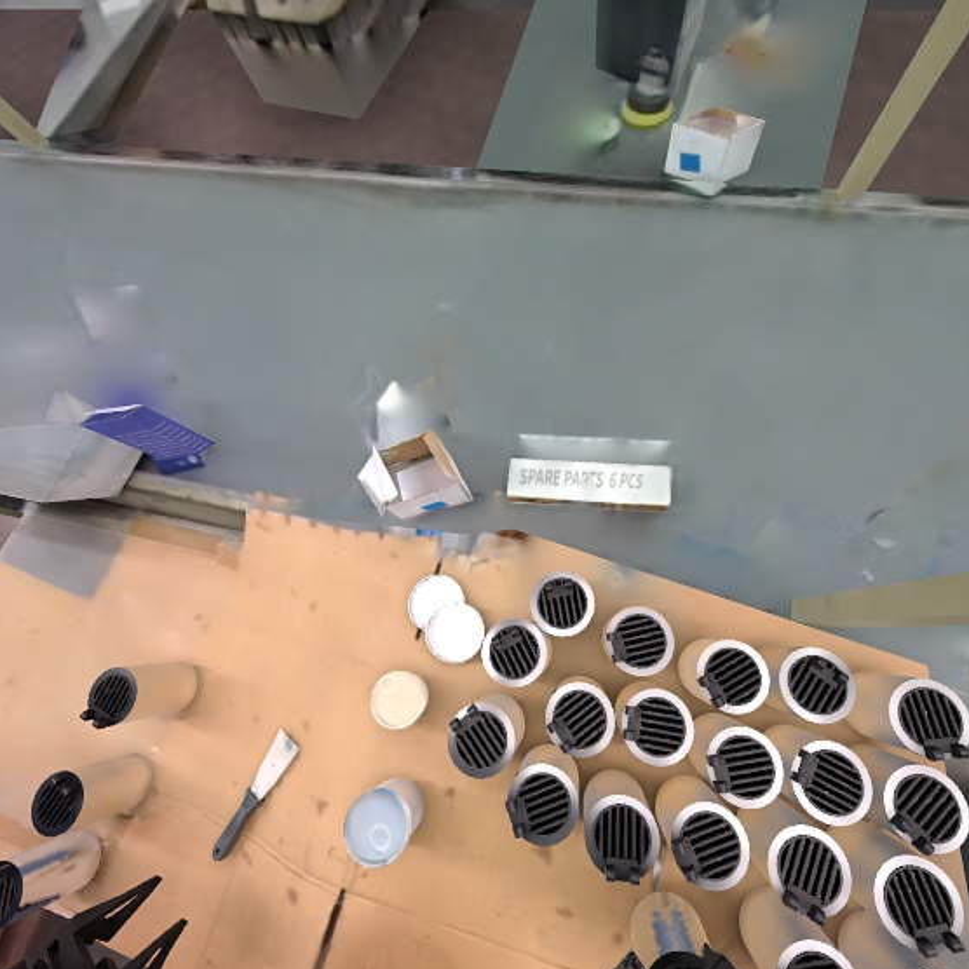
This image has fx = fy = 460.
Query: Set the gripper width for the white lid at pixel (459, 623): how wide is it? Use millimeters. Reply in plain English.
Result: The white lid at pixel (459, 623): about 88 millimetres.
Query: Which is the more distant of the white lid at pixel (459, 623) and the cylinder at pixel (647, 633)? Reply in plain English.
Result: Probably the white lid.
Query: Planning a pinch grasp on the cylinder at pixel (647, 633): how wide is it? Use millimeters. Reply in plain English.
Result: It's about 87 millimetres across.
